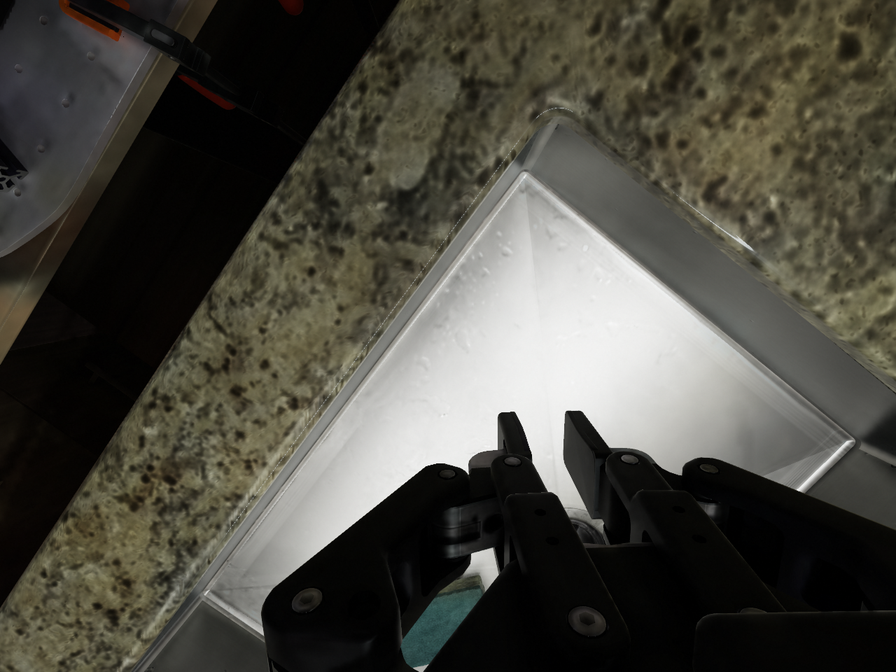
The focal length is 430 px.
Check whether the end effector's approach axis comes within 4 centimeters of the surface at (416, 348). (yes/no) no
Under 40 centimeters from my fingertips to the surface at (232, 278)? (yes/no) yes
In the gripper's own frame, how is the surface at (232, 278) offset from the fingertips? 15.2 centimeters to the left, then 5.2 centimeters up, then 8.1 centimeters forward
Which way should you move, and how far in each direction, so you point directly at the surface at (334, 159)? 9.3 centimeters to the left, then 11.3 centimeters up
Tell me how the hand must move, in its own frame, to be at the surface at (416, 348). 6.5 centimeters to the left, then 2.2 centimeters down, then 23.0 centimeters forward
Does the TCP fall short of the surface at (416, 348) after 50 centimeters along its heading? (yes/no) no
